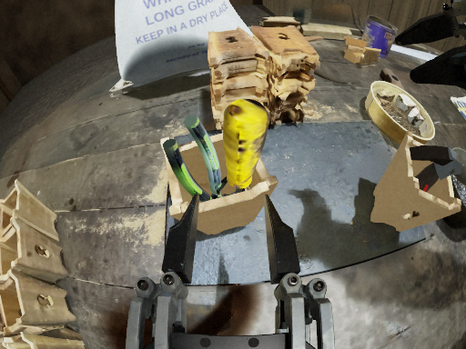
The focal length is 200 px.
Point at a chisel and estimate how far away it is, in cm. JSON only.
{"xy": [250, 138], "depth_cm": 15.0}
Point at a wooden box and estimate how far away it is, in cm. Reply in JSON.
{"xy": [50, 311], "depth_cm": 21.3}
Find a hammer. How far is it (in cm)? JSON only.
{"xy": [452, 162], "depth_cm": 16.1}
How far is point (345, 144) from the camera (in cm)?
42.6
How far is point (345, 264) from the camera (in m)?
0.294
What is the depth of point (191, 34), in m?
0.393
